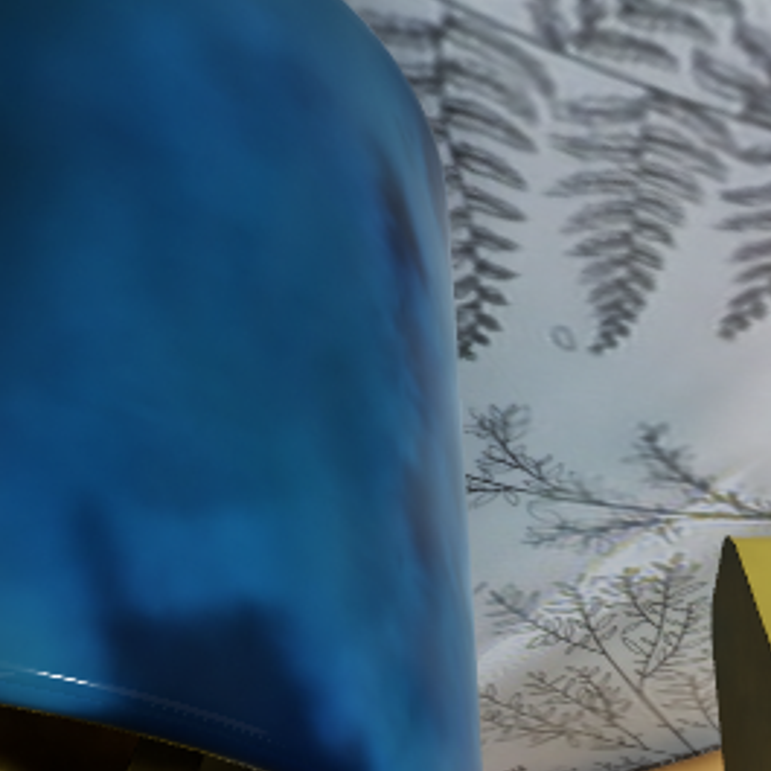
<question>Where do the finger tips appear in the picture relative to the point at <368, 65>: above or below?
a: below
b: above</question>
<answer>a</answer>
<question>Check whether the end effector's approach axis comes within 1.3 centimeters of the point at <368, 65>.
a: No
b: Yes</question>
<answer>a</answer>
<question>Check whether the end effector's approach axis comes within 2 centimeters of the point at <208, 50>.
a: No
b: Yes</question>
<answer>a</answer>
